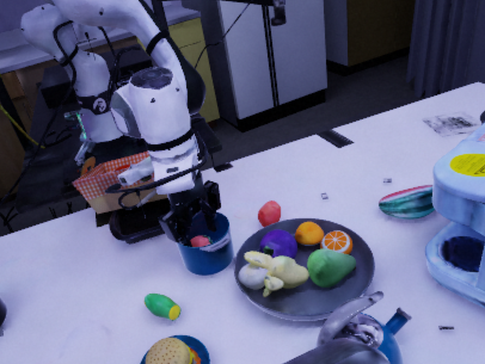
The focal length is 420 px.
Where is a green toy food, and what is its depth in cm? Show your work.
Pixel: (319, 271)
Edges: (308, 267), (355, 267)
Span in the image = 355 − 308 = 47 px
Actual span ≈ 8.5 cm
Depth = focal length × actual span / span in the image = 420 × 8.5 / 47 = 76.0 cm
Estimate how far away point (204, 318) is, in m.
0.743
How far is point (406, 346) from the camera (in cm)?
62.6
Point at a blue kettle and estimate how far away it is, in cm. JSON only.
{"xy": [335, 326], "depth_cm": 54.3}
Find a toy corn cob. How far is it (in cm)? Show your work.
Pixel: (155, 306)
Edges: (144, 300), (180, 312)
Span in the image = √((180 − 144)² + (312 − 300)²) = 38 px
Actual span ≈ 6.8 cm
Depth = focal length × actual span / span in the image = 420 × 6.8 / 38 = 75.2 cm
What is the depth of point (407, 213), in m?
0.832
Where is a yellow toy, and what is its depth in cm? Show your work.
Pixel: (294, 275)
Edges: (240, 271), (305, 281)
Span in the image = √((305 − 240)² + (281 − 271)²) = 66 px
Actual span ≈ 11.4 cm
Depth = focal length × actual span / span in the image = 420 × 11.4 / 66 = 72.5 cm
